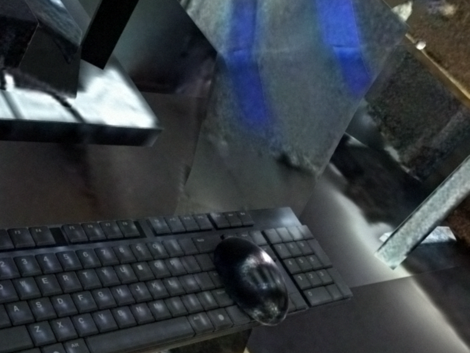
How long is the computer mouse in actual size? Approx. 9.1 cm
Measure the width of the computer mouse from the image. Approx. 5.1 cm
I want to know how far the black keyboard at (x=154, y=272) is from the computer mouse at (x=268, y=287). Approx. 10.2 cm
